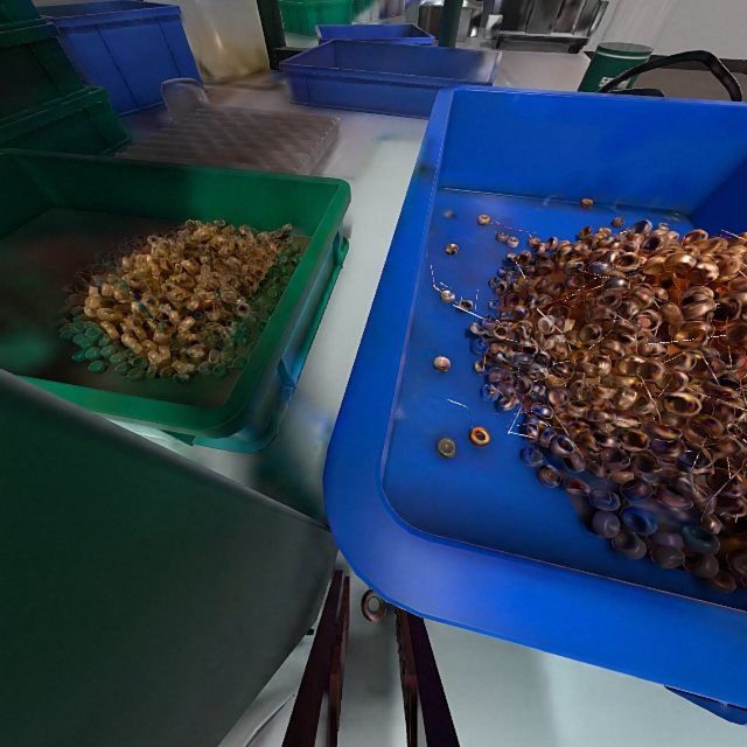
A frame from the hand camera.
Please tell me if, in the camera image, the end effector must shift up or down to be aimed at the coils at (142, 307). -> up
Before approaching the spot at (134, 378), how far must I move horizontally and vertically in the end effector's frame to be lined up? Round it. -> 6 inches left, 4 inches up
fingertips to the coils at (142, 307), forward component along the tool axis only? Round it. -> 3 inches
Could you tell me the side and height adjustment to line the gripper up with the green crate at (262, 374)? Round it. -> 2 inches left, 4 inches up
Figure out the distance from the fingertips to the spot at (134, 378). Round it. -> 8 inches
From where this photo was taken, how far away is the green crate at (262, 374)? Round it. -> 5 inches
